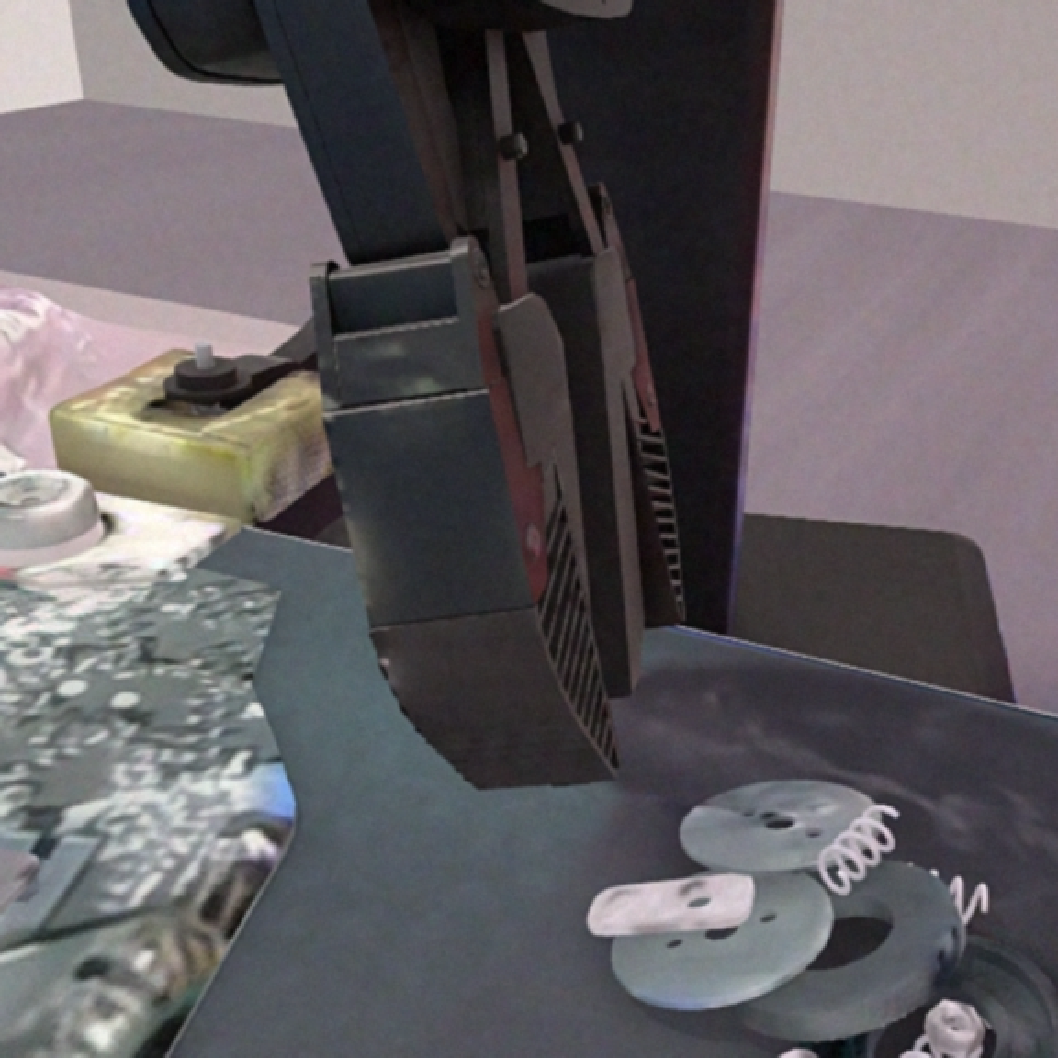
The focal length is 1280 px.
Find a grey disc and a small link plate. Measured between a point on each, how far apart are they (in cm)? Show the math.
Grey disc: pixel (788, 945), depth ≈ 24.1 cm
Small link plate: pixel (640, 899), depth ≈ 26.3 cm
Offset in the image plane ≈ 2.9 cm
Depth offset = 26.3 - 24.1 = 2.2 cm
Distance = √(offset in the image plane² + depth offset²) = √(2.9² + 2.2²) = 3.6 cm
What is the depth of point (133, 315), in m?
1.199
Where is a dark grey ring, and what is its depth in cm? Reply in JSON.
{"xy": [888, 983], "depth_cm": 22.5}
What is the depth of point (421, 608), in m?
0.186
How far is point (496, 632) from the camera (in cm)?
18.5
